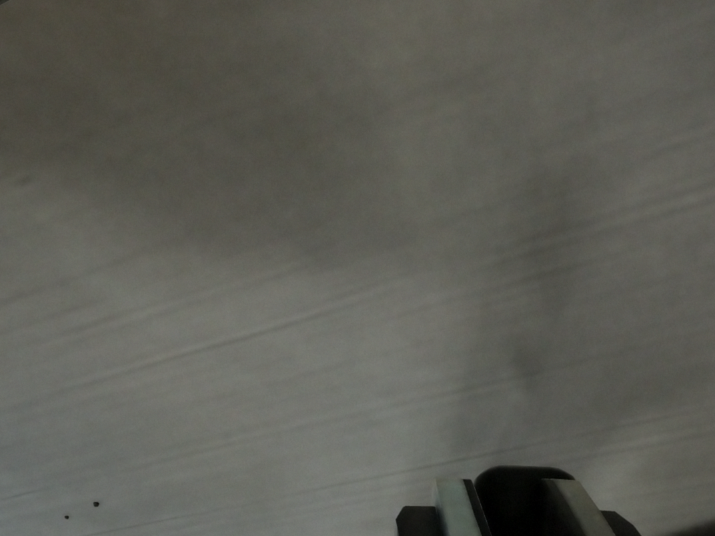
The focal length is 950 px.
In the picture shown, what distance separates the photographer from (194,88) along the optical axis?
150 millimetres

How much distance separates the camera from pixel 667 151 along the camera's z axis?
0.485ft

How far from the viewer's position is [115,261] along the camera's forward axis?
7.17 inches

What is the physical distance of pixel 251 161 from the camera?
0.159m

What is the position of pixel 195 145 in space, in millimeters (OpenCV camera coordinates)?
(-27, -20, 158)

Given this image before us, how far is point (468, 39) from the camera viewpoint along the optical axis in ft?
0.450

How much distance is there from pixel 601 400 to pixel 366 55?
95 millimetres

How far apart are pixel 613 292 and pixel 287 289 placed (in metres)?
0.061

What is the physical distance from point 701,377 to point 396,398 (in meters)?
0.062

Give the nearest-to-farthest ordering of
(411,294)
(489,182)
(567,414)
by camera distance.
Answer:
(489,182) → (411,294) → (567,414)

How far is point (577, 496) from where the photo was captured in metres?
0.155

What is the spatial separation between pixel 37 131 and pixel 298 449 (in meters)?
0.100

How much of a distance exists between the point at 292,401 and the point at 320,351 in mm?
20

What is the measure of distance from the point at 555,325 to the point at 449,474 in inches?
2.35

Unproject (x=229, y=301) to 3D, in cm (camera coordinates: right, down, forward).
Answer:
(-2.5, 0.7, 18.7)

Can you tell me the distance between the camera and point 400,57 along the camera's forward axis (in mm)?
141

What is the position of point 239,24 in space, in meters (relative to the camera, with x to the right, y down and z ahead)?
(-0.017, -0.036, 0.140)

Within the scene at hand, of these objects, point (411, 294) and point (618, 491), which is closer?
point (411, 294)

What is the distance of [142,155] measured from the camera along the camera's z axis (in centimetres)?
16.1

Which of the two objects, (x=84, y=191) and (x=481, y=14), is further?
(x=84, y=191)

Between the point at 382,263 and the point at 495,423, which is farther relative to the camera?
the point at 495,423

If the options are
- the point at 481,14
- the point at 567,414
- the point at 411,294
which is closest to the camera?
the point at 481,14

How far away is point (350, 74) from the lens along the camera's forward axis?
0.473 ft
